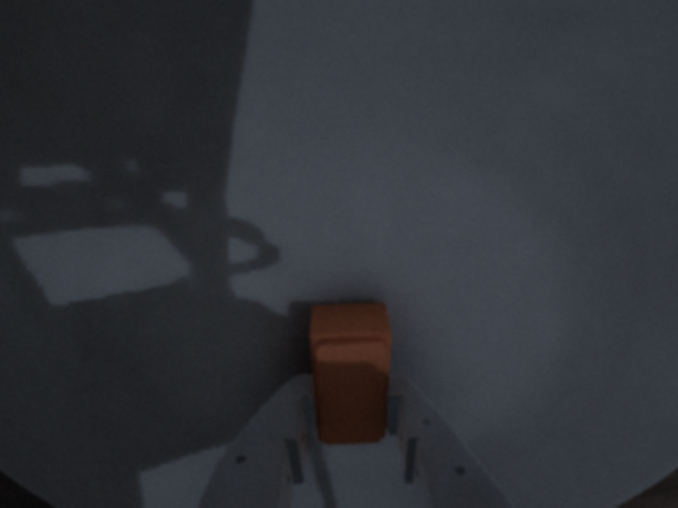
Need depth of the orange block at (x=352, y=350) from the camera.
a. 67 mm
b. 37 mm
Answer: a
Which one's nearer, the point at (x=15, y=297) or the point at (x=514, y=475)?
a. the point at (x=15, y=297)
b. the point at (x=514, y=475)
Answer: a
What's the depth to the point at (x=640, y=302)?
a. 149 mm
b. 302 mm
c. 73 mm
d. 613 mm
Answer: c
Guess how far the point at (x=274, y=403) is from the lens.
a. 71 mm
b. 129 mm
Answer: a
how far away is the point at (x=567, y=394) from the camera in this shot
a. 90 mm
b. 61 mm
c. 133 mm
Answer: a
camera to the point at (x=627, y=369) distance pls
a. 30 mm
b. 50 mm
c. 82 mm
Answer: c
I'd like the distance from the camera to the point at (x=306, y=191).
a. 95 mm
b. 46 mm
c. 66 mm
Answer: c
